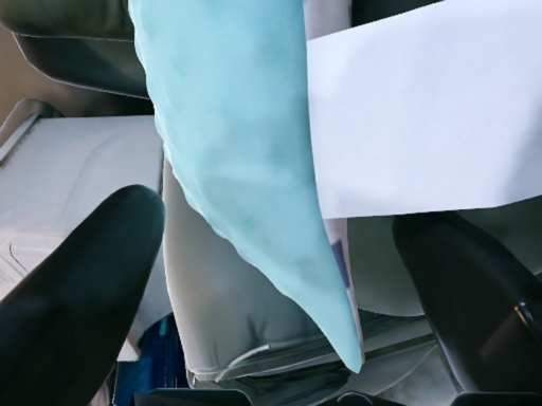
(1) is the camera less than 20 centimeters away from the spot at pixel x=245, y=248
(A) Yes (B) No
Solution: A
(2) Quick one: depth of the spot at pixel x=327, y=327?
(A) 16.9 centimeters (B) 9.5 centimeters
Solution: B
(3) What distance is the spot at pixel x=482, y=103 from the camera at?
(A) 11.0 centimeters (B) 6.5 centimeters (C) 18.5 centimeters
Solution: B
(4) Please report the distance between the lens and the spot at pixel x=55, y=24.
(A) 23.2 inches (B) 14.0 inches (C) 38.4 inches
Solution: A
